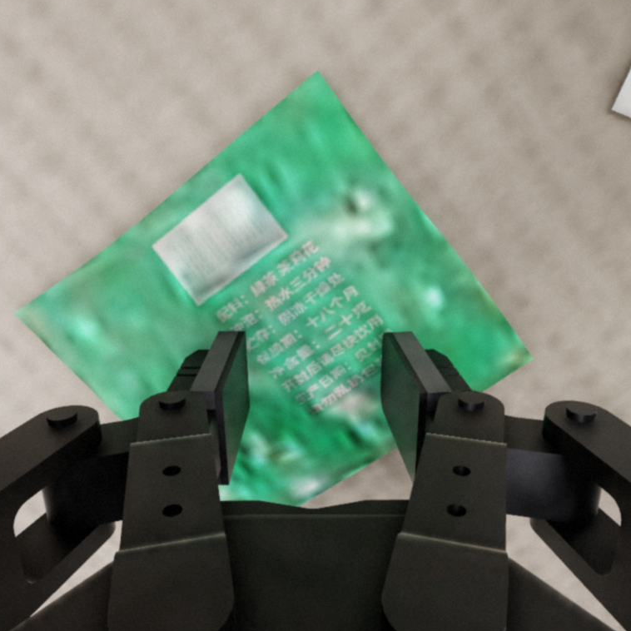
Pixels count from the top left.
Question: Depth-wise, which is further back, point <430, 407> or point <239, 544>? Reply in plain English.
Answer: I think point <430, 407>.

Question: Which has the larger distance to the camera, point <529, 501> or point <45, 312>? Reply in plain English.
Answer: It's point <45, 312>.

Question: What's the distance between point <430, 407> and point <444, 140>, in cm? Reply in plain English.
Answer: Looks like 6.4cm.

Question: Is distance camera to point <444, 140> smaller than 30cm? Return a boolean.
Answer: True

